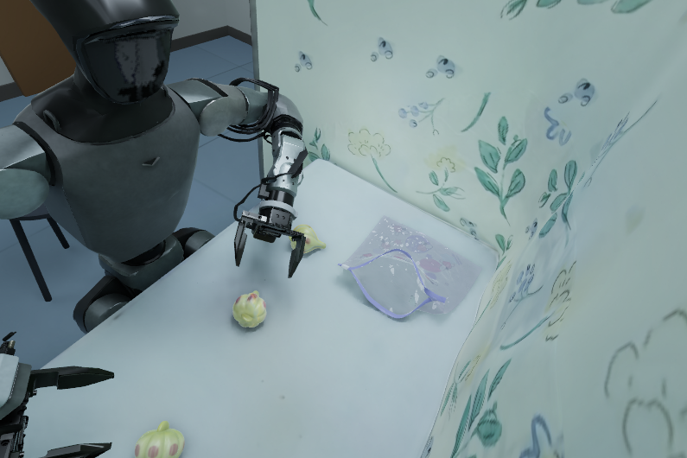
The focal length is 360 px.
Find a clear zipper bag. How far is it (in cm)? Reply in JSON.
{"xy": [430, 280], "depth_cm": 74.5}
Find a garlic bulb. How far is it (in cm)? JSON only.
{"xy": [250, 313], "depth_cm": 63.3}
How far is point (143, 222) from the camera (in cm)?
57.6
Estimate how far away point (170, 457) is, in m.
0.478
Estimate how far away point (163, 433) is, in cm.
48.7
